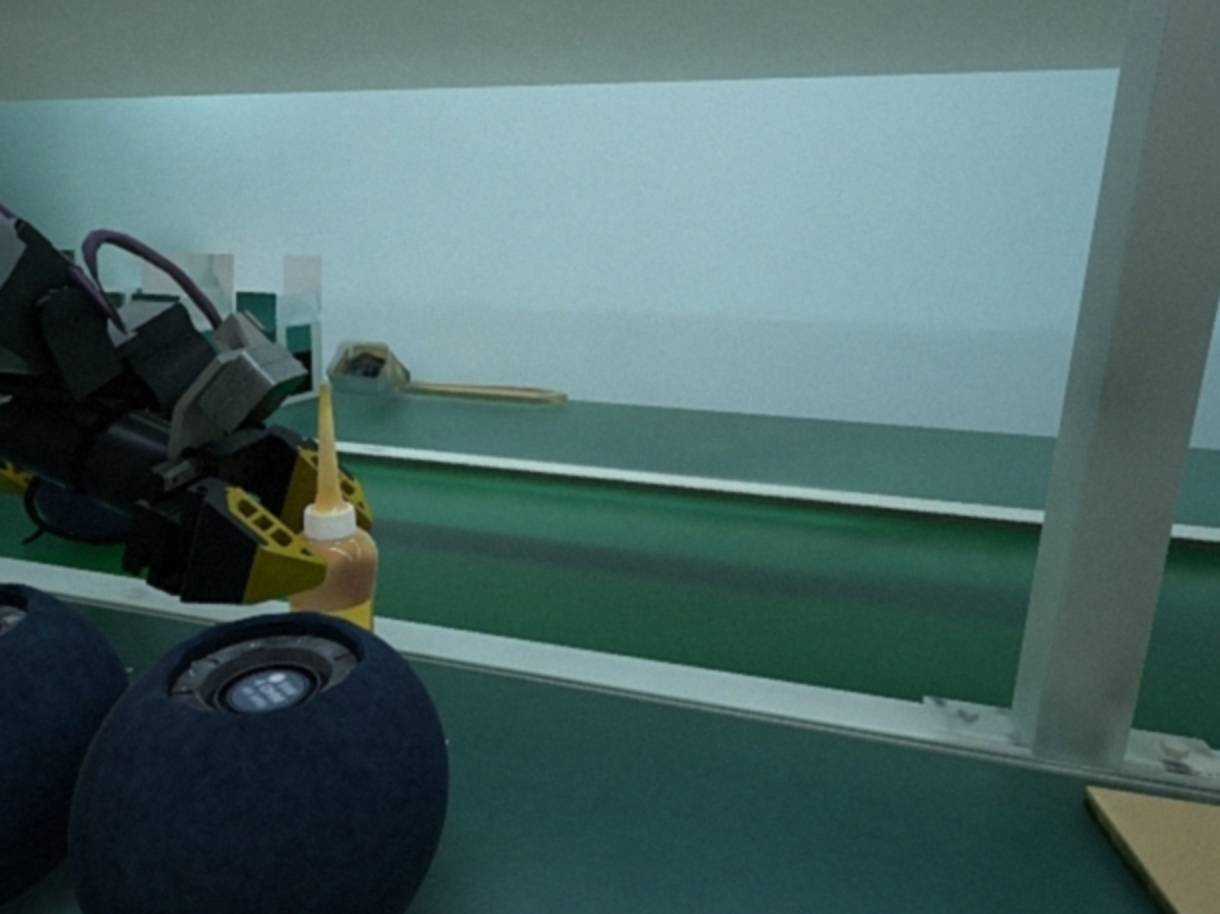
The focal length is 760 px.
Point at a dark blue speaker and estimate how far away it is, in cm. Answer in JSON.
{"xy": [289, 759], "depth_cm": 23.5}
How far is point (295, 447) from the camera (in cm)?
45.8
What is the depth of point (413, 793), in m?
0.258
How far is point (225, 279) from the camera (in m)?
1.226
